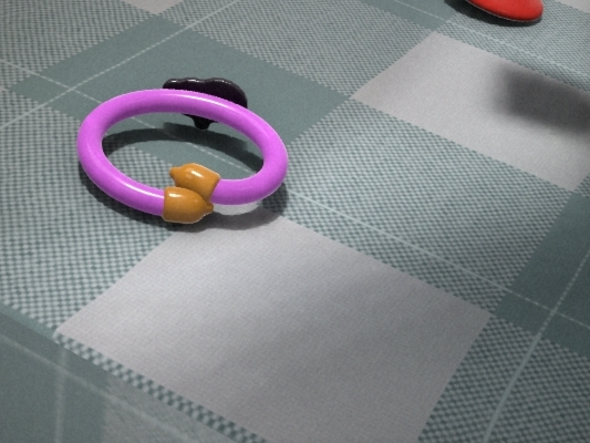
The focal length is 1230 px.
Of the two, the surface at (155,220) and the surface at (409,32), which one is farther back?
surface at (409,32)
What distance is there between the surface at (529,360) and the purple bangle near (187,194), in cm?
9.4
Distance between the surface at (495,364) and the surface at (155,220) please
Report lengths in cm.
9.2
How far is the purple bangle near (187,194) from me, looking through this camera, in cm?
30.8
